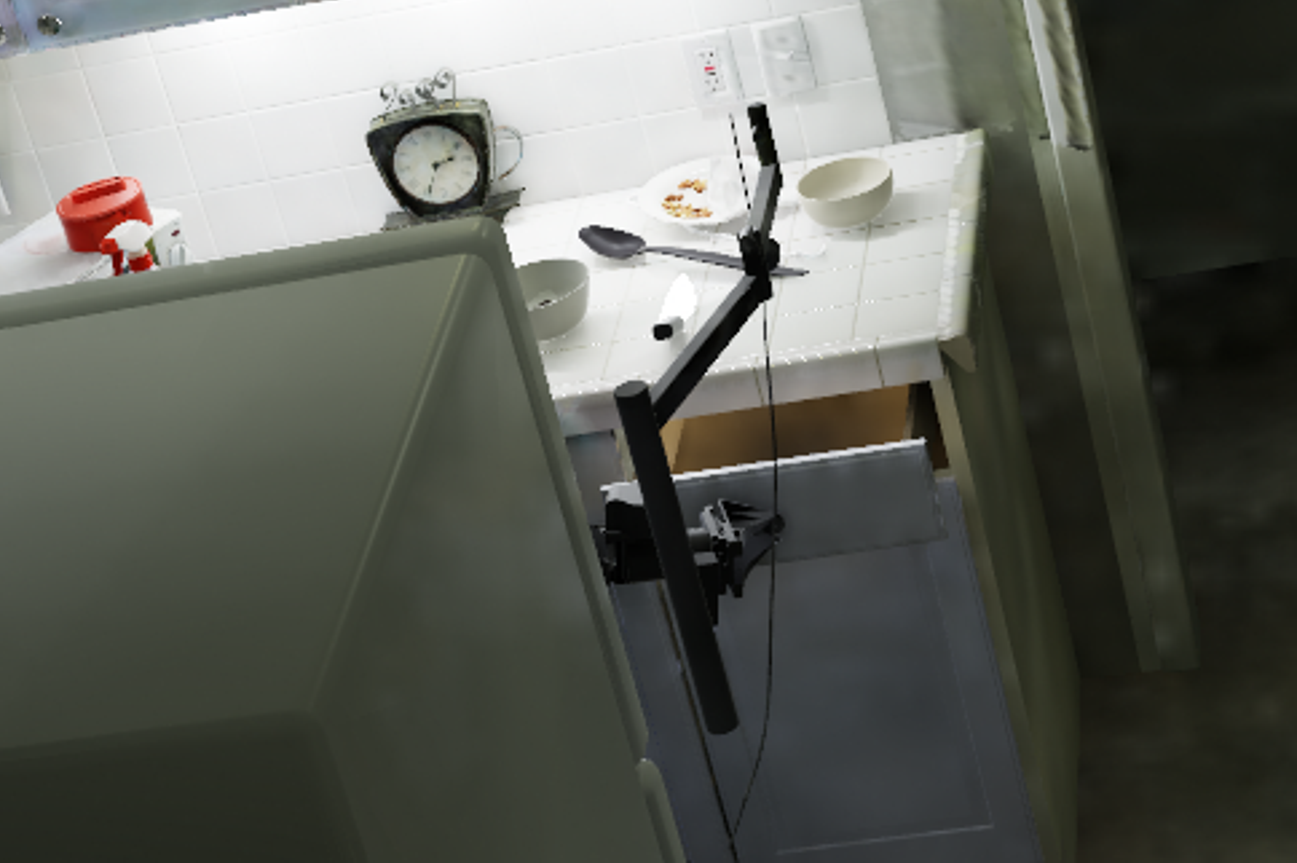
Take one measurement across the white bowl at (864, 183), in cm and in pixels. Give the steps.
Real span ≈ 12.9 cm
Edge pixels: (801, 204), (894, 181)
Span in the image = sqrt((894 - 801)^2 + (204 - 181)^2) = 96 px
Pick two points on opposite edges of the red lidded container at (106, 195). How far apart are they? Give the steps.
Real span ≈ 12.2 cm
Edge pixels: (56, 212), (142, 184)
Span in the image = sqrt((142 - 56)^2 + (212 - 184)^2) = 90 px
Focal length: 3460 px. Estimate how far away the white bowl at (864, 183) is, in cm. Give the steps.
Depth = focal length * real span / span in the image = 3460 * 12.9 / 96 = 464.9 cm
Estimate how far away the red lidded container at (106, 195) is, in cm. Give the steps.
Depth = focal length * real span / span in the image = 3460 * 12.2 / 90 = 469.0 cm
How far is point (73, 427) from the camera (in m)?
2.68
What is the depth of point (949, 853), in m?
4.70
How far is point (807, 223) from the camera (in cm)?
472.1
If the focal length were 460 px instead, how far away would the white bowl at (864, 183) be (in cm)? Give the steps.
Depth = focal length * real span / span in the image = 460 * 12.9 / 96 = 61.8 cm
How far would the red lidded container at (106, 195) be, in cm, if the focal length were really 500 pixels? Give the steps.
Depth = focal length * real span / span in the image = 500 * 12.2 / 90 = 67.8 cm
